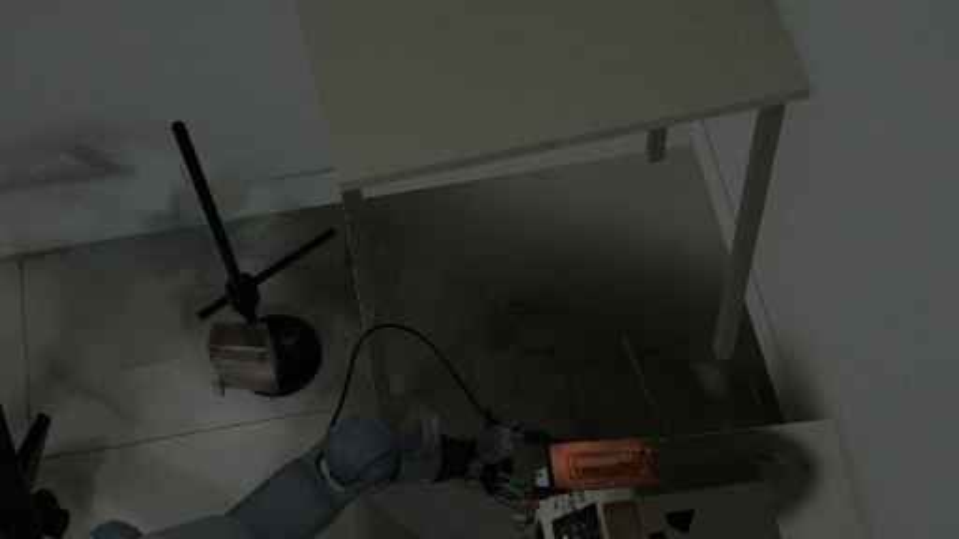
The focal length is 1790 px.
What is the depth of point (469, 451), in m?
2.441
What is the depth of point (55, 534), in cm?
284.7
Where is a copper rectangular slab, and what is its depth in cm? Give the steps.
Pixel: (581, 457)
Edge pixels: (547, 469), (653, 461)
Span in pixels = √((653 − 547)² + (469 − 461)²) = 106 px
Actual span ≈ 15.0 cm
Distance = focal length × actual span ÷ span in pixels = 1790 × 15.0 ÷ 106 = 253.3 cm
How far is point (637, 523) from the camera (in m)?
2.411
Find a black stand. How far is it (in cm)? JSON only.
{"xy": [293, 334], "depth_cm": 304.2}
